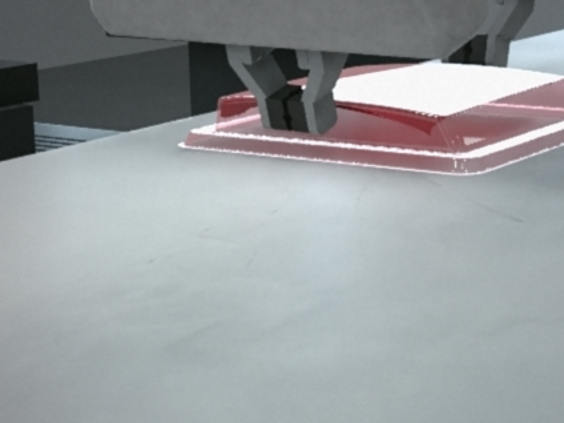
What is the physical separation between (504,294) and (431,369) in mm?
83

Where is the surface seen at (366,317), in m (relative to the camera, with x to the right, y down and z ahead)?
(0.027, 0.033, 0.535)

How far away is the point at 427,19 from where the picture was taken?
708 mm

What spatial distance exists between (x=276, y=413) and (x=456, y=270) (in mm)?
157

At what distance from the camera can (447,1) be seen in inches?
27.71

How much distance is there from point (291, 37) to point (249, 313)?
23.9 centimetres

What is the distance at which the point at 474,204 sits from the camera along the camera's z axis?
0.69 metres

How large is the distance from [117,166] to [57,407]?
348mm

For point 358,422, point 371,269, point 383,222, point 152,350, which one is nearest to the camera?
point 358,422

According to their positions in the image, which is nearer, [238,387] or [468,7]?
[238,387]

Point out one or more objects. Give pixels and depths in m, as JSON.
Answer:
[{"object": "red rectangular slab", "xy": [430, 101], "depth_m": 0.802}]

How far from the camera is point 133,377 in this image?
48.3 cm

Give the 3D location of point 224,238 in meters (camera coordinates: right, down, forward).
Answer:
(-0.022, 0.010, 0.648)

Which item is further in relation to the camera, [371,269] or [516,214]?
[516,214]

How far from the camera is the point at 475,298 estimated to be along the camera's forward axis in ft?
1.81

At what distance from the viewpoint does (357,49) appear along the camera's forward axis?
74.0 cm

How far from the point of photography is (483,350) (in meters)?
0.50

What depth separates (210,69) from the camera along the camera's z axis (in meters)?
1.32
